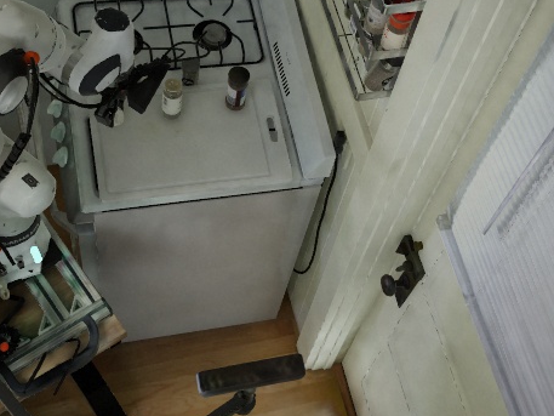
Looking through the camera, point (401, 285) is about 2.21m away.
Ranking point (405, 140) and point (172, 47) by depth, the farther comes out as point (172, 47).
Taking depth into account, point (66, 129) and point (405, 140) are 0.91m apart.
